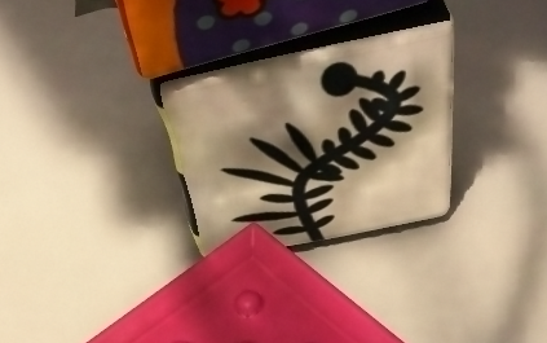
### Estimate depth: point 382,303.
33.9 cm

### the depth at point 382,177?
33.4 cm

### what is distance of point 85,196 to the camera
37.6 cm

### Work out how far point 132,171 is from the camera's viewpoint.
38.2 cm

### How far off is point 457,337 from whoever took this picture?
32.9 cm

